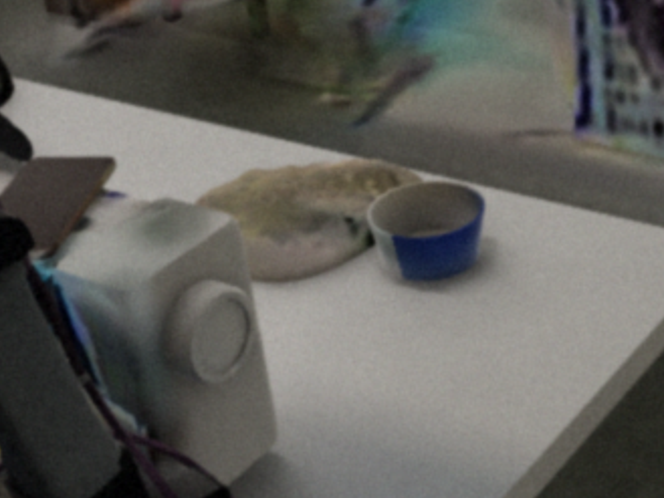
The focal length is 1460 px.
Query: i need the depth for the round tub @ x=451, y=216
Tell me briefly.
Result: The camera is 152.5 centimetres from the round tub @ x=451, y=216.
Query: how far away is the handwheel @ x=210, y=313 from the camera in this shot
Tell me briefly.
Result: Maybe 109.0 centimetres.
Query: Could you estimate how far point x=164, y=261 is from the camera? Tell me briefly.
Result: About 108.6 centimetres.
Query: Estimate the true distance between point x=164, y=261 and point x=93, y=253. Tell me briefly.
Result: Looks like 6.0 centimetres.
